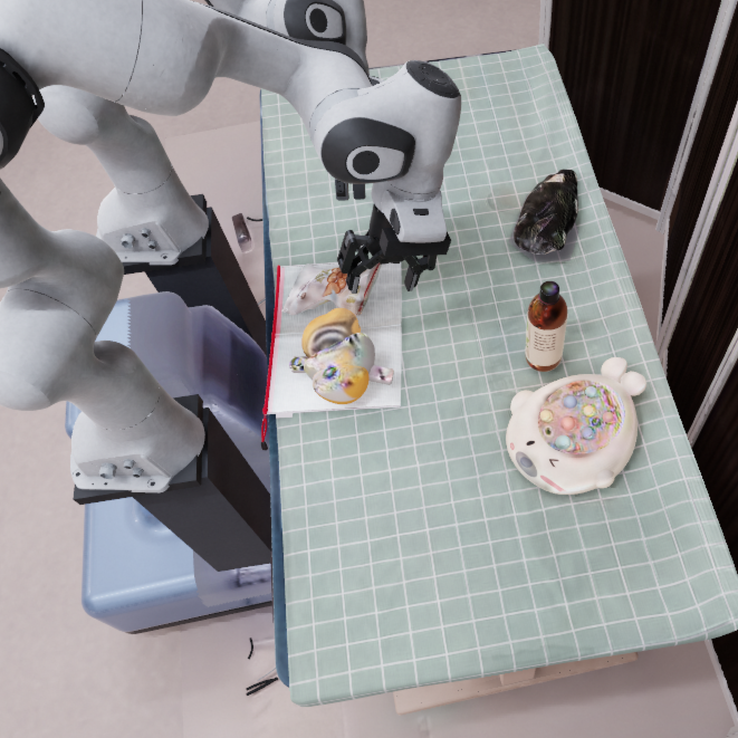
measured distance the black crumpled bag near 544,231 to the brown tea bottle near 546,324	328 mm
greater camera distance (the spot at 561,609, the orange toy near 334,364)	the orange toy near 334,364
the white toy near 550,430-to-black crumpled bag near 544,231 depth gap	271 mm
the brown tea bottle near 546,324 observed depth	1104 mm
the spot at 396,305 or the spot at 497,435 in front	the spot at 497,435
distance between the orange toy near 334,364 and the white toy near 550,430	372 mm
